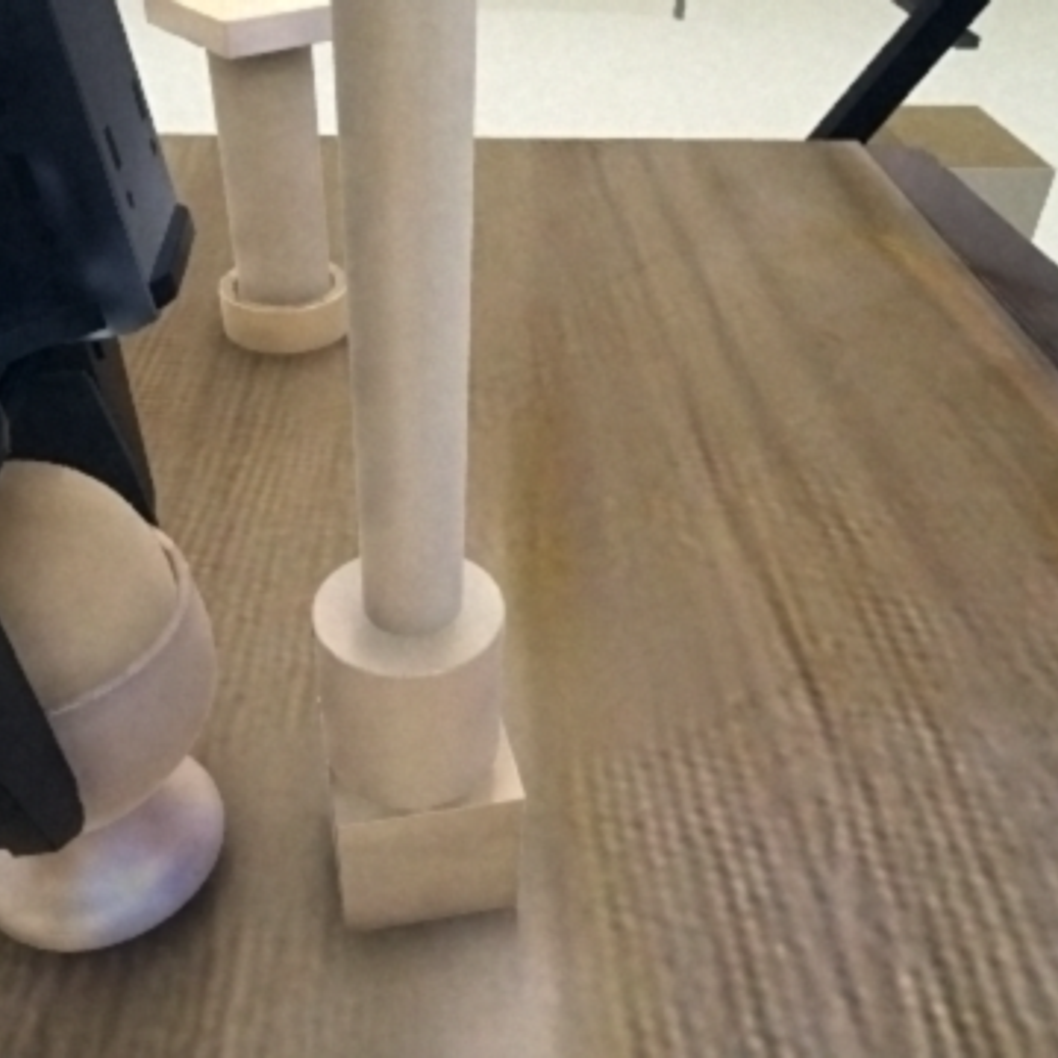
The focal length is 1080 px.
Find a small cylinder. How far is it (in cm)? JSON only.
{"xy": [436, 686], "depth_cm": 15.2}
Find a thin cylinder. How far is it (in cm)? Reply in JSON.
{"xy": [401, 315], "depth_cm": 12.3}
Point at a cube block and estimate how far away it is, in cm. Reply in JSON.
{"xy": [480, 824], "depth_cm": 17.2}
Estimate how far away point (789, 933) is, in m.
0.186
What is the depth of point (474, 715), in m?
0.161
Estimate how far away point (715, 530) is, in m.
0.274
